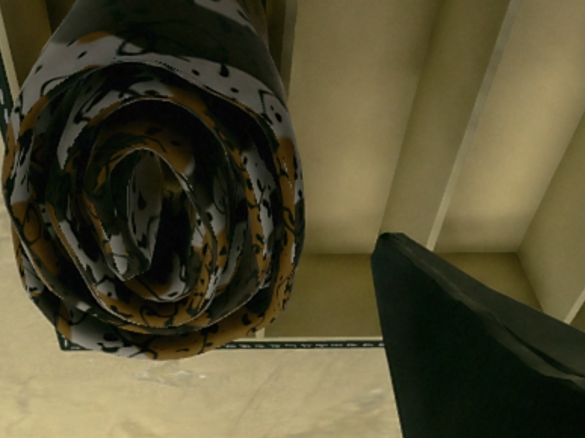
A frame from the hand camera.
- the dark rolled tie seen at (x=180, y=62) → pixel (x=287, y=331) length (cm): 13.7
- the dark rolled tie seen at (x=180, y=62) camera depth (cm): 12.2
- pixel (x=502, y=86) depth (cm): 22.3
